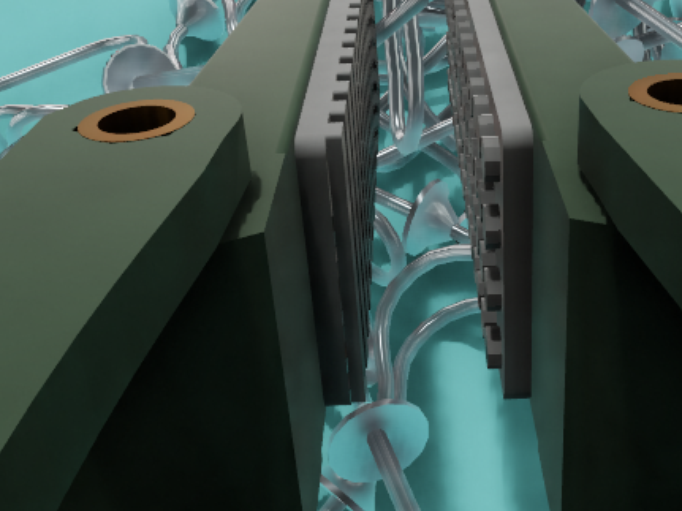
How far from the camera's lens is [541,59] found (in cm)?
6.7

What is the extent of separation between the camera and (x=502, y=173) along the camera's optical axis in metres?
0.060

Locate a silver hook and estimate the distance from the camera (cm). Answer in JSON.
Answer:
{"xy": [420, 228], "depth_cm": 14.2}

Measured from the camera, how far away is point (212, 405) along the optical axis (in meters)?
0.052

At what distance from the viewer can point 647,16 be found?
0.130m

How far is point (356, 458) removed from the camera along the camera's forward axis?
0.115 m

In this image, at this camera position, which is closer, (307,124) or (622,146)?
(622,146)

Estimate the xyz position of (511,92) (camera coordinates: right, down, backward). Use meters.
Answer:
(0.012, -0.011, -0.064)

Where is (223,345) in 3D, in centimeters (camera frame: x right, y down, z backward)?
(-0.6, 0.5, -5.0)

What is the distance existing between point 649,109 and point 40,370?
0.101 ft

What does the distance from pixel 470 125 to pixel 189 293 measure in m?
0.037

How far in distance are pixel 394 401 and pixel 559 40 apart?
2.10 inches

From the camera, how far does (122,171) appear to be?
44 mm

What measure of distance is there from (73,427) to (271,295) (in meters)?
0.018

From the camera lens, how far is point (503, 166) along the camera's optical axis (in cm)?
5.9

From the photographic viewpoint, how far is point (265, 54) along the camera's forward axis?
73 millimetres
